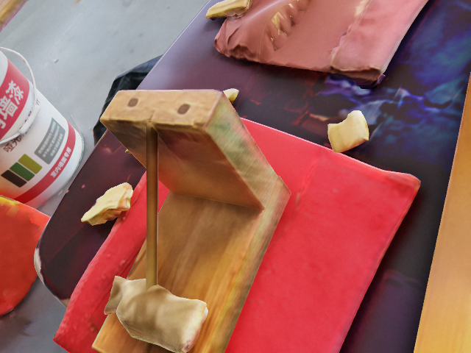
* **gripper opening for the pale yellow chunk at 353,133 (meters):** 0.021
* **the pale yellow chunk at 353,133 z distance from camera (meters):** 0.243
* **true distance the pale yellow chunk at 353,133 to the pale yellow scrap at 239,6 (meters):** 0.160
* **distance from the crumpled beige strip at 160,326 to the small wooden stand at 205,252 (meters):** 0.042
